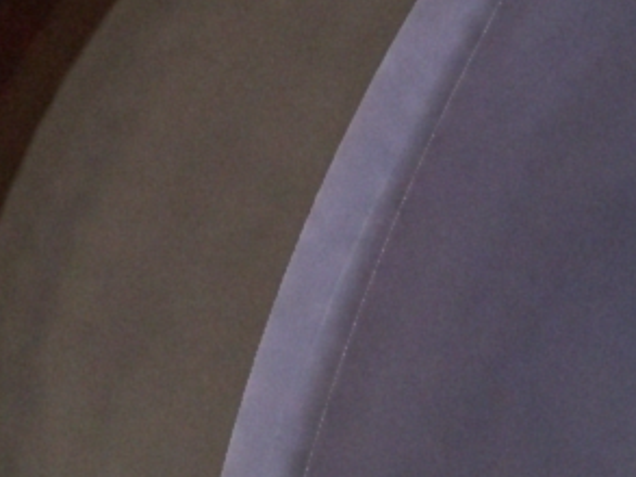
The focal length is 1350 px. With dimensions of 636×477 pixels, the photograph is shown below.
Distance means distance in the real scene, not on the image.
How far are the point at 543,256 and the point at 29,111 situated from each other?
5.1cm

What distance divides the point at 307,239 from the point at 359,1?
3.10 inches

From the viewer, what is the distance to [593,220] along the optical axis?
0.117 metres

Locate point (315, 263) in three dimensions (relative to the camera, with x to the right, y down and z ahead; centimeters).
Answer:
(0.0, 0.1, 7.6)

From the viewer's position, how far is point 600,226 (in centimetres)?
11.8

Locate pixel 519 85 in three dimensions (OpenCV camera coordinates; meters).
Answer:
(0.016, -0.012, 0.107)

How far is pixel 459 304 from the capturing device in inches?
4.30

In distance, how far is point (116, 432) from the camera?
0.491 feet

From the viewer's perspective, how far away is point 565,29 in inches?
4.29

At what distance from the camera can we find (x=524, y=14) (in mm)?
104

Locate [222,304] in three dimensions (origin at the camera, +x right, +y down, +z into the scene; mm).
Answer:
(-11, 8, 153)

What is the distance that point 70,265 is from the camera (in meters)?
0.143

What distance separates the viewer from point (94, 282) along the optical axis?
14.5 centimetres

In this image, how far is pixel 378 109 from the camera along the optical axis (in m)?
0.077
